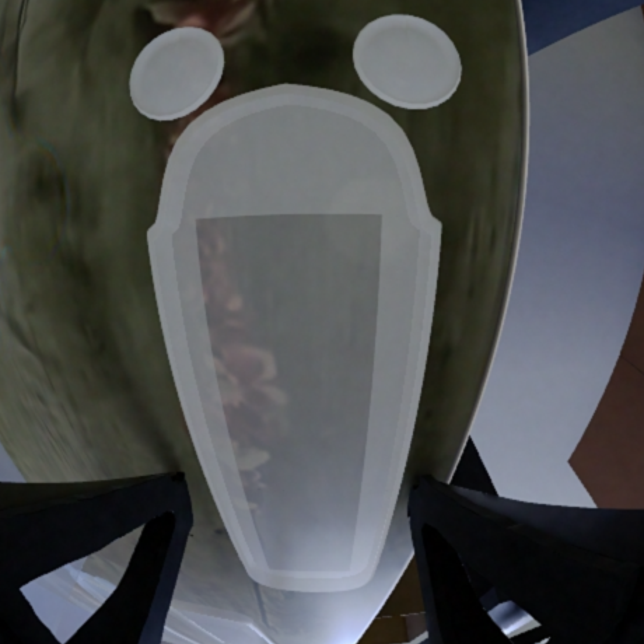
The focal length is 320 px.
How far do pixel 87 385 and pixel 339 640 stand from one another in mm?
268

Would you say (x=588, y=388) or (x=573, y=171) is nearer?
(x=573, y=171)

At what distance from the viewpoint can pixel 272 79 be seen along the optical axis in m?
0.040

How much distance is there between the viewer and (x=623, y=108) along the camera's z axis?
0.550 m

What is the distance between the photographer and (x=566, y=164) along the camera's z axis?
26.00 inches

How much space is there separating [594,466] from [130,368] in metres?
1.649

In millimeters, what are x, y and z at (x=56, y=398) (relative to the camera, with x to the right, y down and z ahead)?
(-74, 22, 68)

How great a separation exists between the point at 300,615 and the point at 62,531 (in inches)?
6.80

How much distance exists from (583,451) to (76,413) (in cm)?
169.8

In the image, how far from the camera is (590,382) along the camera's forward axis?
0.961 m

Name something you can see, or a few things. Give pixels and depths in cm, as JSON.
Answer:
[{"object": "small clear silicone cover", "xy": [335, 266], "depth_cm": 5.3}]

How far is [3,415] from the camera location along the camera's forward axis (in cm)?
7.4

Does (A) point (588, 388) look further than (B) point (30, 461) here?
Yes

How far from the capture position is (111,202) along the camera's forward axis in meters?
0.048

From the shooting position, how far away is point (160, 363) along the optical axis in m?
0.061

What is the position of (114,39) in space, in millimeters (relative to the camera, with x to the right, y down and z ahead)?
(-39, -52, 35)

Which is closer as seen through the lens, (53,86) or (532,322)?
(53,86)

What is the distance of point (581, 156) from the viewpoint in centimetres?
64.3
